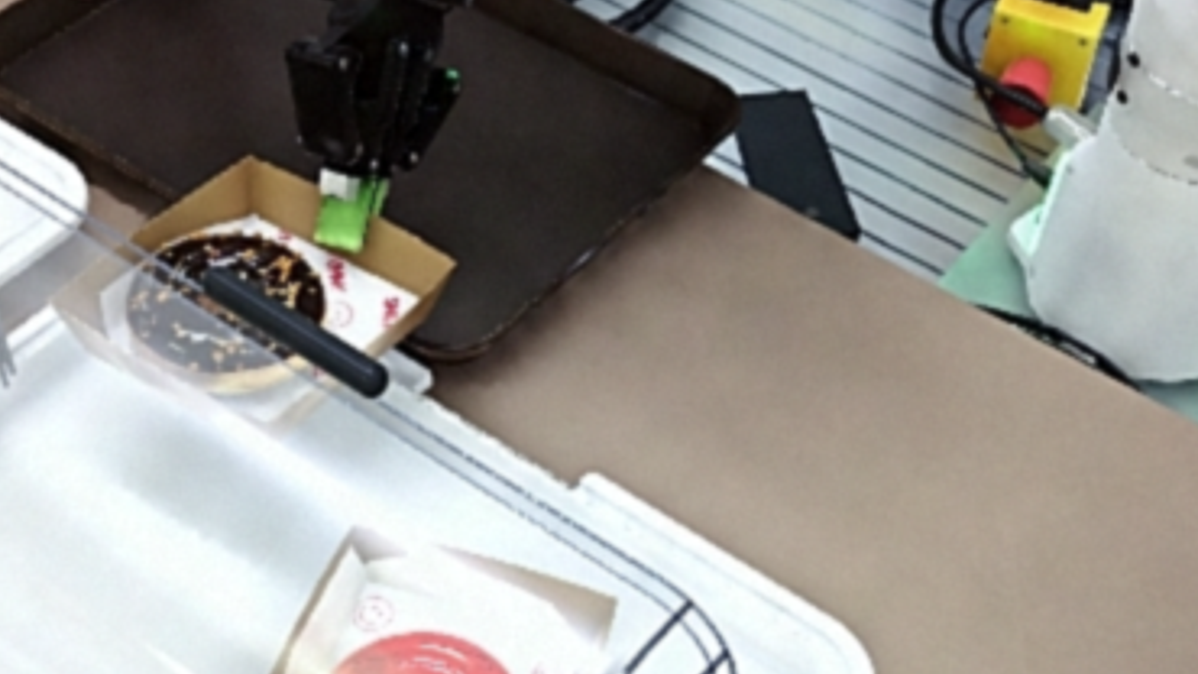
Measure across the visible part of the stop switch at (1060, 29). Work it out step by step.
Actual size ≈ 7.4 cm
Opposite edges: (994, 7), (1100, 42)
Size in the image = √((1100 - 994)² + (42 - 7)²) = 112 px
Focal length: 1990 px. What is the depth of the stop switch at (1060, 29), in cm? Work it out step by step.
Distance from the camera = focal length × actual size / size in the image = 1990 × 7.4 / 112 = 131.5 cm
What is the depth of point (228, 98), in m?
1.159
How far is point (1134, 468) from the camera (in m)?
1.011
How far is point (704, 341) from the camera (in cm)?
105.6
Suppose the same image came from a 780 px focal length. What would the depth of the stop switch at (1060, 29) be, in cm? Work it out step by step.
Distance from the camera = focal length × actual size / size in the image = 780 × 7.4 / 112 = 51.5 cm
